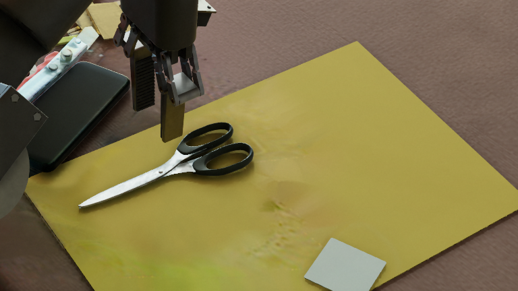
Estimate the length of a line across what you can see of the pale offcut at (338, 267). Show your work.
True span ≈ 6.0 cm
Edges: (317, 257), (373, 283)
Span in pixels = √((373 - 317)² + (283 - 257)²) = 62 px
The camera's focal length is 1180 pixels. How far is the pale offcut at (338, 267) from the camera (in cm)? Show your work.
Depth = focal length × true span / span in pixels = 1180 × 6.0 / 62 = 114.2 cm
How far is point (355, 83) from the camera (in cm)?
133.2
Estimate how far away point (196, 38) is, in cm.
137.4
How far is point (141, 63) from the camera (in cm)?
112.2
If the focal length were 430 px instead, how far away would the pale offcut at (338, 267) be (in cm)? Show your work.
Depth = focal length × true span / span in pixels = 430 × 6.0 / 62 = 41.6 cm
